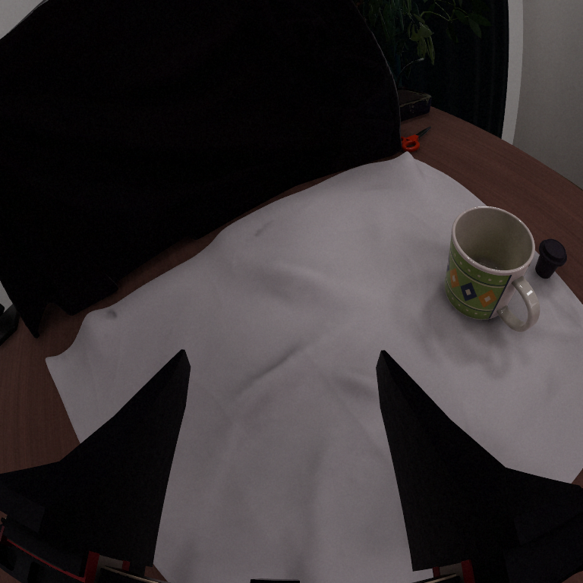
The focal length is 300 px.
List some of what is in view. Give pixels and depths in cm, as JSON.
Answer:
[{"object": "coffee cup", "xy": [482, 290], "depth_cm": 22.6}, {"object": "small dark container", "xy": [547, 265], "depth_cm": 24.6}]

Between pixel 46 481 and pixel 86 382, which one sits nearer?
pixel 46 481

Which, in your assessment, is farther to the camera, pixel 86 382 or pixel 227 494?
pixel 86 382

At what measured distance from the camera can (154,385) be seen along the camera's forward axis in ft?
0.284

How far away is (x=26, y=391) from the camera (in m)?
0.371

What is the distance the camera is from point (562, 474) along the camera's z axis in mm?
153

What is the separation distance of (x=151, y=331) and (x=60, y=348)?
0.224m

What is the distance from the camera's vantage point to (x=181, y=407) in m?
0.098

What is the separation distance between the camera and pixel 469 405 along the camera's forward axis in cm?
22.3

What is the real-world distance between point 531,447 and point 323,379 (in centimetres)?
21.1

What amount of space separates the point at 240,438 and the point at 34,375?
43.5cm

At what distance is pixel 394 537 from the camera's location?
0.577ft

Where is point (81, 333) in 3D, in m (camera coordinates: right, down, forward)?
(-0.321, 0.064, 0.380)

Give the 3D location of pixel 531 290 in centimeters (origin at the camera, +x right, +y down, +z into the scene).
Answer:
(19.7, -0.1, 19.3)

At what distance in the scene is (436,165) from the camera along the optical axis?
1.412 feet

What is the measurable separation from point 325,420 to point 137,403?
0.207 metres

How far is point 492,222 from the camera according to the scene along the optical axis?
9.68 inches

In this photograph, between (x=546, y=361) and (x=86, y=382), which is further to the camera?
(x=86, y=382)
